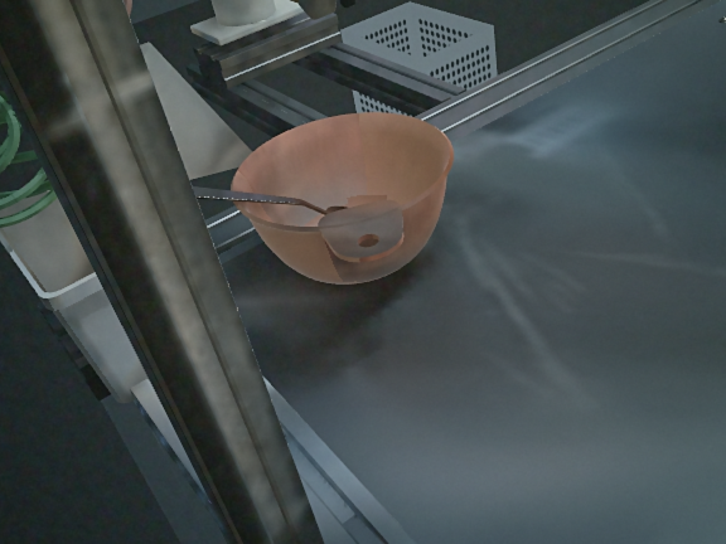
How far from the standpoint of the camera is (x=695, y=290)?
1.395ft

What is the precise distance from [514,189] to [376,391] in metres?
0.20

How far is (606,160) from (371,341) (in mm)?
237

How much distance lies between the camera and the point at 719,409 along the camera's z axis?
0.36 m

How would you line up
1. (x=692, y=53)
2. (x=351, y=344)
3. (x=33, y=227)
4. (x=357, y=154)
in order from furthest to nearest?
(x=692, y=53) > (x=357, y=154) > (x=33, y=227) > (x=351, y=344)

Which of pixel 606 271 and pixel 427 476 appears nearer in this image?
pixel 427 476

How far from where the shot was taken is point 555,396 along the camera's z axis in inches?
15.09

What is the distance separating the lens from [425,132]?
49.5 centimetres

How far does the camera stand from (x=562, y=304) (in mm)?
436

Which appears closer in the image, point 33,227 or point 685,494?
point 685,494

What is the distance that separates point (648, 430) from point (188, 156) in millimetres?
311

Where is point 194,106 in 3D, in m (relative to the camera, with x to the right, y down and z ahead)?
(-0.106, -0.105, 0.494)

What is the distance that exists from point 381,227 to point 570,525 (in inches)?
6.95

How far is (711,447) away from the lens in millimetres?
342

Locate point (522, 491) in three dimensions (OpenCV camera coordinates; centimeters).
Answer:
(7.2, 9.9, 34.3)

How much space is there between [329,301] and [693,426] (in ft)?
0.73

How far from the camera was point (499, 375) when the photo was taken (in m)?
0.40

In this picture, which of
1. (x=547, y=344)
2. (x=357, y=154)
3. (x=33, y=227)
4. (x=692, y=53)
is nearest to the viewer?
(x=547, y=344)

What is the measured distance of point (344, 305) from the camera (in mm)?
470

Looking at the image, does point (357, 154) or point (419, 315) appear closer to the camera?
point (419, 315)

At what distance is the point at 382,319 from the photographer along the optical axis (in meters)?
0.45

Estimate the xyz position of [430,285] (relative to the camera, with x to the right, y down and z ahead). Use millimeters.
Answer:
(42, 8, 471)

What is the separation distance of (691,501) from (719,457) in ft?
0.09
